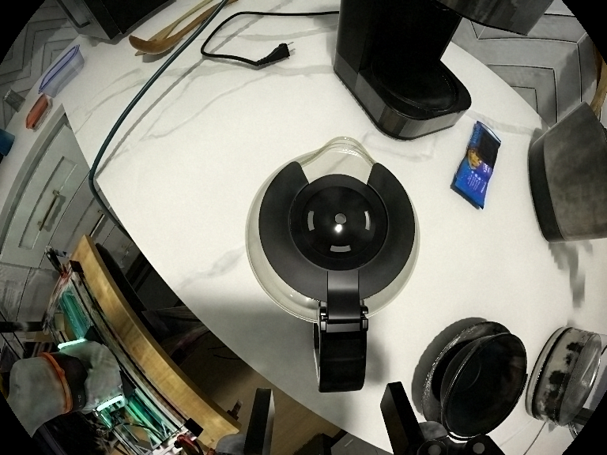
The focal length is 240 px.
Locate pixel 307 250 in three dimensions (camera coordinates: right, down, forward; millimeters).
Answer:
(2, 12, 131)

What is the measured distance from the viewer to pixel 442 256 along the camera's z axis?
224mm

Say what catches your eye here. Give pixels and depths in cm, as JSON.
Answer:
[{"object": "drawer", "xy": [47, 202], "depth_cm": 43.5}, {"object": "glass coffee pot", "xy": [348, 259], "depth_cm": 13.0}, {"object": "brown wooden spoon", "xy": [157, 47], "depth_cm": 27.5}, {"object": "black container", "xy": [492, 383], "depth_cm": 16.6}, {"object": "black power cord", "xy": [279, 50], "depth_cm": 27.0}]

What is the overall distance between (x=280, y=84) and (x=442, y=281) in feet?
1.027

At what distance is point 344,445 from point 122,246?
4.545 ft

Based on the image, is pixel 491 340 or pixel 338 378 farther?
pixel 491 340

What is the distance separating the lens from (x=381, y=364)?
0.661ft

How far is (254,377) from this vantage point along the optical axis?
1.008m

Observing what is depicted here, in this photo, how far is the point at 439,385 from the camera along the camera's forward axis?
0.190 m

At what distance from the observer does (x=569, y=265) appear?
21.0 centimetres

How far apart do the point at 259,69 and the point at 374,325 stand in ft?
1.173

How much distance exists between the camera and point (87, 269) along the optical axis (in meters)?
0.414

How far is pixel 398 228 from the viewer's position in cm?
13.0

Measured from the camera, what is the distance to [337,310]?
0.386ft

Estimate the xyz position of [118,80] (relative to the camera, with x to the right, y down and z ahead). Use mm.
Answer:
(-370, -295, 307)

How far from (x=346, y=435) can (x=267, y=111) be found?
50.26 inches

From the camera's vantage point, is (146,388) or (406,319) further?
(146,388)

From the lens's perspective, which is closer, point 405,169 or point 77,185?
point 405,169
